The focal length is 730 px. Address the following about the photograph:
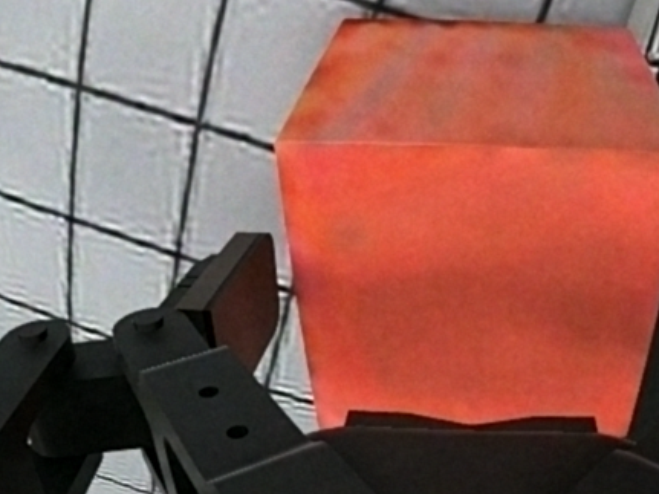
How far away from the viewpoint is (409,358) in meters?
0.142

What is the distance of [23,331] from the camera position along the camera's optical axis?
10.7cm

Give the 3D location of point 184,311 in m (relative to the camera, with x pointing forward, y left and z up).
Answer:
(0.117, 0.024, -0.010)

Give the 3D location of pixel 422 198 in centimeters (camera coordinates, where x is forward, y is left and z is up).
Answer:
(12.0, -1.5, 0.8)

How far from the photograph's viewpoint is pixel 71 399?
0.107 meters

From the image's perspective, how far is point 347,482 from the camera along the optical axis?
6.4 cm

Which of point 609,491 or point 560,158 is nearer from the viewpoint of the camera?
point 609,491

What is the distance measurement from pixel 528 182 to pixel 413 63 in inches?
1.71

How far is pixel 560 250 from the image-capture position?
4.78 inches

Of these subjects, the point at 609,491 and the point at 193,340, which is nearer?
the point at 609,491

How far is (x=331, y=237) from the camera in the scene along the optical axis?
0.128 meters

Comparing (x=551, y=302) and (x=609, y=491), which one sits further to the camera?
(x=551, y=302)

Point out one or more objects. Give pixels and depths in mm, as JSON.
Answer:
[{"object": "orange red cube", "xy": [502, 139], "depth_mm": 114}]

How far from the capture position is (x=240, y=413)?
0.079 meters

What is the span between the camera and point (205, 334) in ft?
0.387

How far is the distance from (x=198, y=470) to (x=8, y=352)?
5.0 centimetres

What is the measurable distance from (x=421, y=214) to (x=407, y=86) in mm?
28

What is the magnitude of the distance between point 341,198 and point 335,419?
0.184ft
